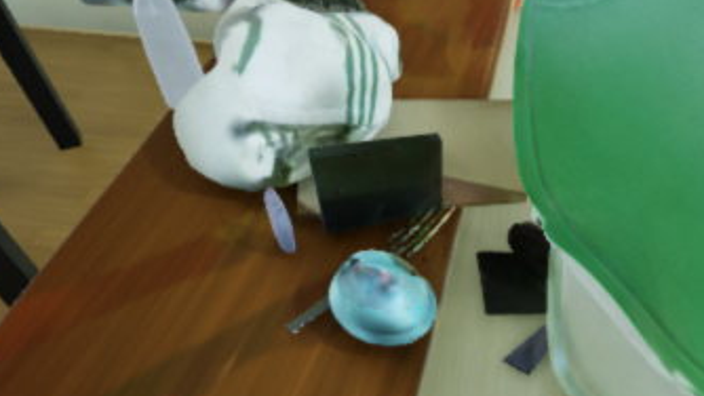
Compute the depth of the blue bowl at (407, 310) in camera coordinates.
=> 389 millimeters
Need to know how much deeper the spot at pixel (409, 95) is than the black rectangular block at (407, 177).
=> 151 millimeters
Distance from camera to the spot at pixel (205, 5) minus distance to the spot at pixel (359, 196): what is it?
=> 283 millimeters
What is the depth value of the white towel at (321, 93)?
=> 508 millimeters
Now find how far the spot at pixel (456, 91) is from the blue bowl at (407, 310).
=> 301 millimeters
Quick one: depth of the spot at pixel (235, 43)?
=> 528 millimeters
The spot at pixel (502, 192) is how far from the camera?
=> 506 millimeters
